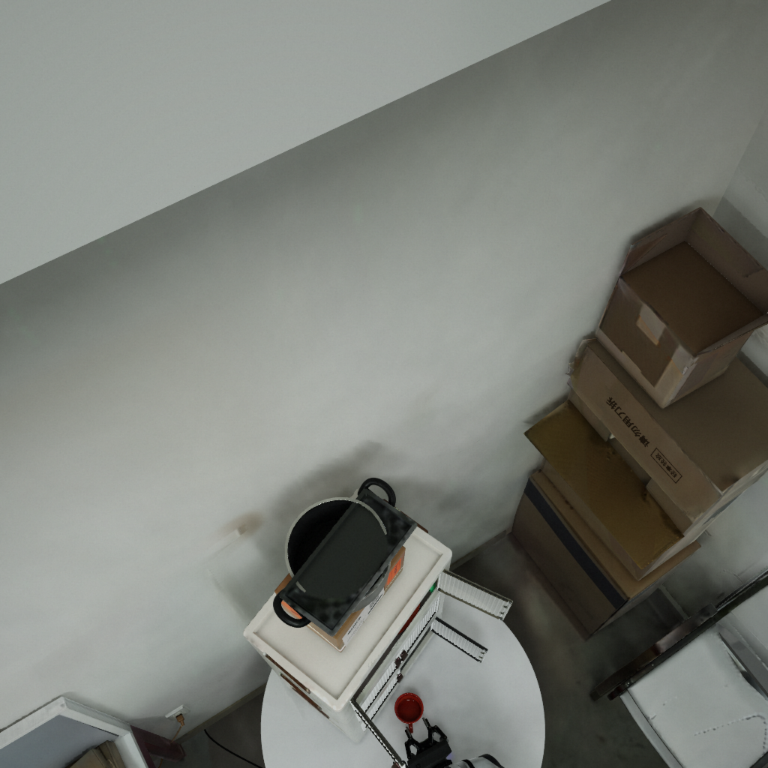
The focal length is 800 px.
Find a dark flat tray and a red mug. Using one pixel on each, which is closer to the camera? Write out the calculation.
Dark flat tray: at (337, 580), depth ≈ 170.4 cm
Red mug: at (409, 703), depth ≈ 259.6 cm
Depths: 170.4 < 259.6
Closer: dark flat tray
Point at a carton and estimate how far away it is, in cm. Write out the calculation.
Location: (676, 310)
Edges: (621, 365), (740, 245)
Apparent size = √((740 − 621)² + (365 − 245)²) = 169 px
Real size ≈ 43.3 cm
Depth = focal length × real size ÷ apparent size = 800 × 43.3 ÷ 169 = 205.0 cm
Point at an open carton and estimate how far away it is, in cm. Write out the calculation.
Location: (678, 489)
Edges: (583, 339), (725, 503)
Apparent size = √((725 − 583)² + (503 − 339)²) = 217 px
Real size ≈ 57.2 cm
Depth = focal length × real size ÷ apparent size = 800 × 57.2 ÷ 217 = 210.9 cm
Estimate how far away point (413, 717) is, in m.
2.575
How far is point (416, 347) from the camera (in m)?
1.714
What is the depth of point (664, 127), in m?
1.573
